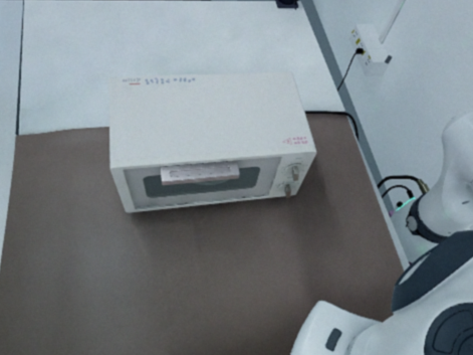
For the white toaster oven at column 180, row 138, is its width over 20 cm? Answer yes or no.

Yes.

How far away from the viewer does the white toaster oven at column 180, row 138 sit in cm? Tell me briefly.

Roughly 67.6 cm from the viewpoint.

